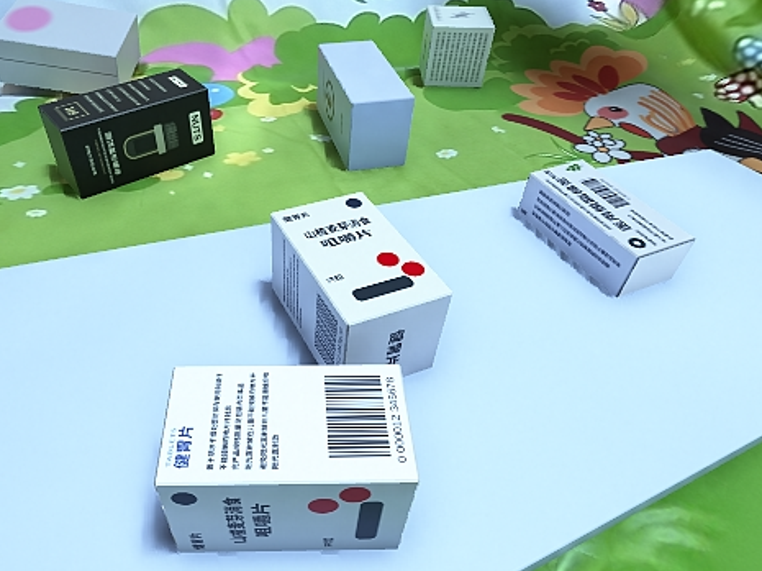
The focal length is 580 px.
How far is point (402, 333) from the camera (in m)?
0.199
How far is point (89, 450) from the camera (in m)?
0.197
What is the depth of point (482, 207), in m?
0.295
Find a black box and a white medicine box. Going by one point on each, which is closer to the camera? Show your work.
Black box: pixel (128, 135), depth ≈ 30.9 cm
White medicine box: pixel (323, 274), depth ≈ 20.0 cm
Comparison: 20.0 < 30.9
Answer: white medicine box
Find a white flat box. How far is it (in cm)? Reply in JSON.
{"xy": [100, 54], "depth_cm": 37.0}
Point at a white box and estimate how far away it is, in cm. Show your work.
Position in the image: (335, 447)
Opposite edges: (157, 459), (415, 457)
Apparent size = √((415 − 157)² + (459 − 457)²) = 258 px
Real size ≈ 6.6 cm
Distance = focal length × real size / apparent size = 580 × 6.6 / 258 = 14.8 cm
